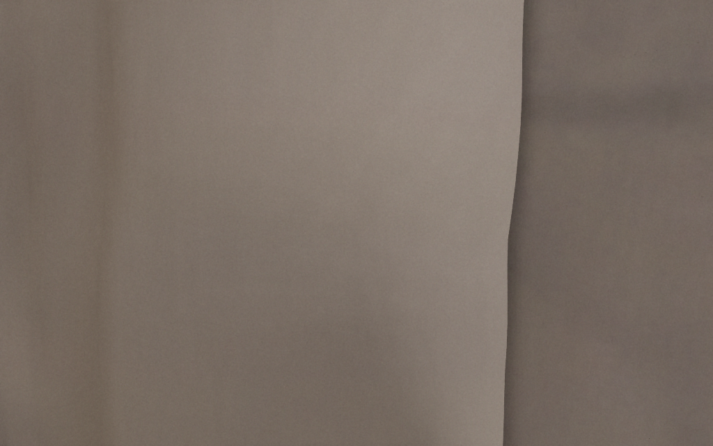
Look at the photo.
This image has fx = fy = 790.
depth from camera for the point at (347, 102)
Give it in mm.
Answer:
115 millimetres
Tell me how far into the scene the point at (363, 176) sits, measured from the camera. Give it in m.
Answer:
0.118 metres
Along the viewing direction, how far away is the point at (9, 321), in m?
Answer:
0.135 metres
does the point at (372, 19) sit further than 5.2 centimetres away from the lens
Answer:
yes
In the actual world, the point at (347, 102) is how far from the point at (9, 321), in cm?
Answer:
7.0 centimetres
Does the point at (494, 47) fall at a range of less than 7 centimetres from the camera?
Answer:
no
